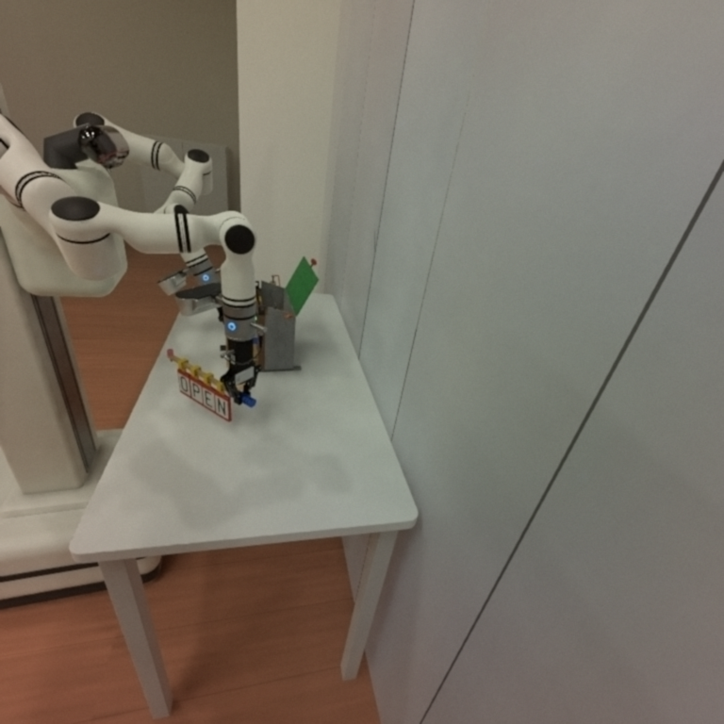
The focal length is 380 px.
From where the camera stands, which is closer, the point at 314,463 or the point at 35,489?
the point at 314,463

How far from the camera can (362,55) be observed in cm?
123.7

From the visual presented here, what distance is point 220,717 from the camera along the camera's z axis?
39.44 inches

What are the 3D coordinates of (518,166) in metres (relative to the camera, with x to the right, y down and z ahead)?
(0.197, -0.247, 0.479)

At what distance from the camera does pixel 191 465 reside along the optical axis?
30.59 inches

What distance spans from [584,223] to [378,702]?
129.0cm

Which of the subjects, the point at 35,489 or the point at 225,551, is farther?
the point at 225,551

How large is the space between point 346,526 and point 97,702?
93.5cm

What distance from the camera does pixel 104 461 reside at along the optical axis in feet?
4.09

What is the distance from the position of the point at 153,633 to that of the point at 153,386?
0.56 m

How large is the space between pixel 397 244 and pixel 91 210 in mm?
591

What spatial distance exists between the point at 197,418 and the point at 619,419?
839mm

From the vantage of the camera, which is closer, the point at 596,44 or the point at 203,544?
the point at 596,44

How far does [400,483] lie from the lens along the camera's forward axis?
0.81 metres

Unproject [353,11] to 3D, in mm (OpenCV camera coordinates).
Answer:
(-28, -1244, 1346)

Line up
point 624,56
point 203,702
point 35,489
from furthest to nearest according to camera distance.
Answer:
point 35,489 → point 203,702 → point 624,56

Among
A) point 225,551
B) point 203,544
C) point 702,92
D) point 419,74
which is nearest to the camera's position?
point 702,92

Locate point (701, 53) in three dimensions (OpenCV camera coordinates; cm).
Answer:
(25.8, -23.4, 28.7)

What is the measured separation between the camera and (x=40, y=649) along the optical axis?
1.07 metres

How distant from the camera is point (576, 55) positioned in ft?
1.29

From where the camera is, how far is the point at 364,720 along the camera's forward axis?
3.400ft

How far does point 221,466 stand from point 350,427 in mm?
313

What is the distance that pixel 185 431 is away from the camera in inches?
33.77
